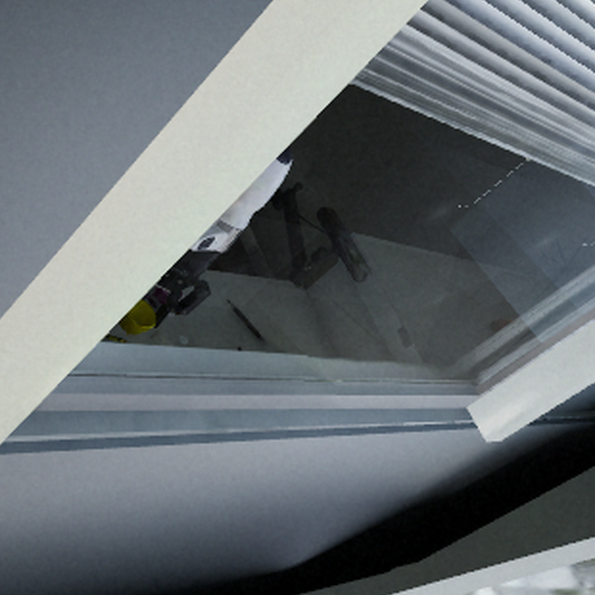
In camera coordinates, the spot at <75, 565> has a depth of 61.2 inches.
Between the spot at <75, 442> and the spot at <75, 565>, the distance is 21.8 inches.
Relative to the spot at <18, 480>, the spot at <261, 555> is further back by 41.0 inches.
